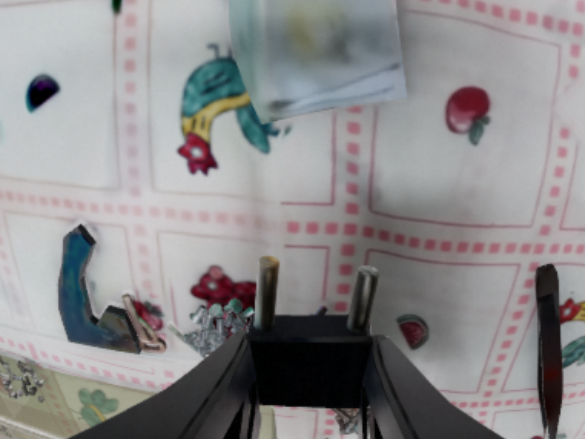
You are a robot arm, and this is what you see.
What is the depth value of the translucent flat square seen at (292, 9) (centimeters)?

11.4 cm

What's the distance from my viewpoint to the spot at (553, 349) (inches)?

6.0 in

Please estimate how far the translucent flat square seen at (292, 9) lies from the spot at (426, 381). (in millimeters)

101 mm

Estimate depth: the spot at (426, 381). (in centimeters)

7.0 cm

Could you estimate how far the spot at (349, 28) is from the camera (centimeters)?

11.4 cm

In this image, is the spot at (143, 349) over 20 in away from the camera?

No

